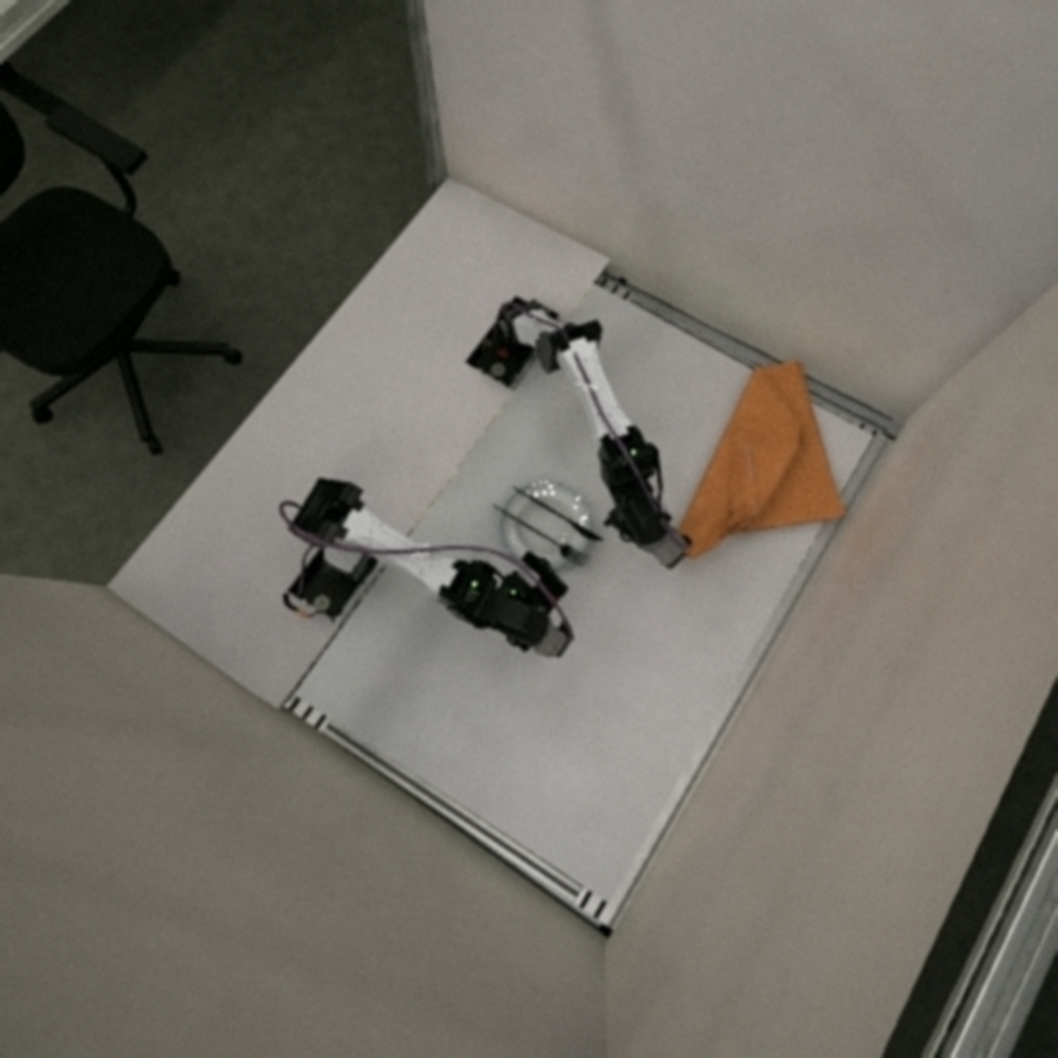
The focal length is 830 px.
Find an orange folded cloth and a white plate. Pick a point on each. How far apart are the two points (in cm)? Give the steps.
Orange folded cloth: pixel (771, 445), depth ≈ 170.6 cm
White plate: pixel (577, 509), depth ≈ 165.6 cm
Offset in the image plane ≈ 42.5 cm
Depth offset = 170.6 - 165.6 = 5.0 cm
Distance = sqrt(offset in the image plane^2 + depth offset^2) = sqrt(42.5^2 + 5.0^2) = 42.8 cm
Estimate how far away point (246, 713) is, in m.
1.43
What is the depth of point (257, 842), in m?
1.02
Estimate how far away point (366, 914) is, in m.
1.02
